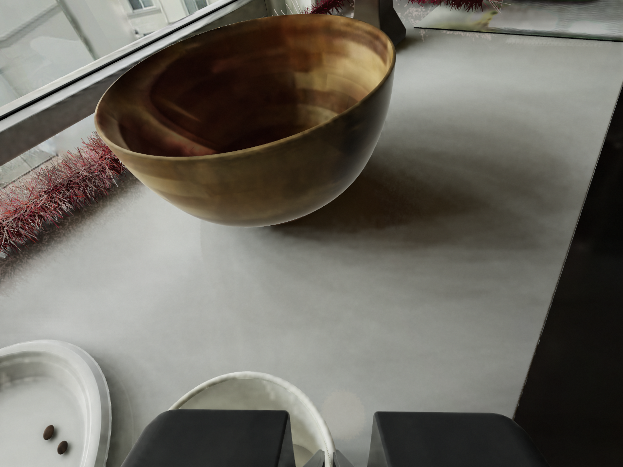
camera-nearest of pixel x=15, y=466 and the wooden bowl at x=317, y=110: Pixel x=15, y=466.
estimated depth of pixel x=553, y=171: 37 cm.
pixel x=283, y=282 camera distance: 33 cm.
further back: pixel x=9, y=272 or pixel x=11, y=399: Pixel x=9, y=272.
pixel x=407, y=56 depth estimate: 61 cm.
